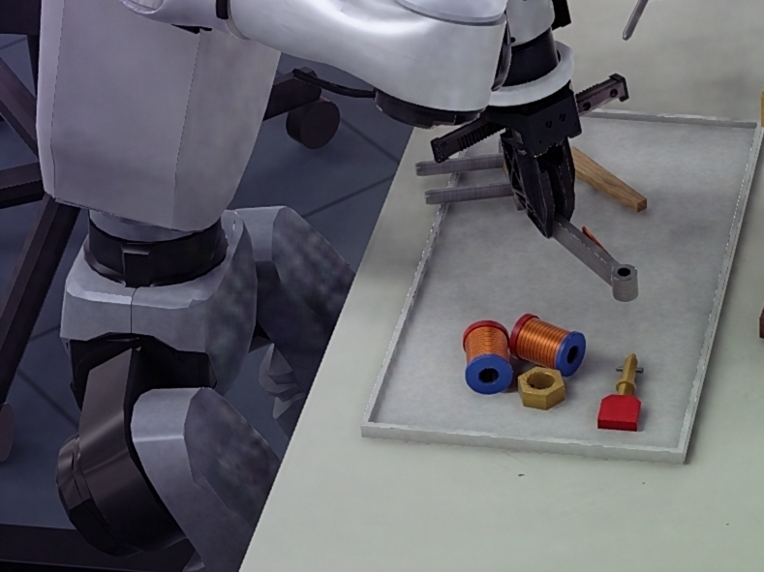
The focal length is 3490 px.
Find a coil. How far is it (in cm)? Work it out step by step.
Position in the image: (485, 376)
Endpoints: (484, 320), (490, 394)
Span in pixels = sqrt((490 - 484)^2 + (394 - 320)^2) = 74 px
Real span: about 4.7 cm
Distance from the camera = focal length * real span / span in pixels = 3490 * 4.7 / 74 = 221.7 cm
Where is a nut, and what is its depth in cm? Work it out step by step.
Position in the image: (558, 390)
Endpoints: (518, 388), (564, 388)
Span in pixels = 564 - 518 = 46 px
Real span: about 2.8 cm
Distance from the camera = focal length * real span / span in pixels = 3490 * 2.8 / 46 = 212.4 cm
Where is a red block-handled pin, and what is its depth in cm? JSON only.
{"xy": [622, 412], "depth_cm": 209.0}
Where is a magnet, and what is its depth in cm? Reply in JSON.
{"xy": [488, 162], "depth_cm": 230.9}
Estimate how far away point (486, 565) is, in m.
2.002
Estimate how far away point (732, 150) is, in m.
2.327
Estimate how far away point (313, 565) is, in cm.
201.0
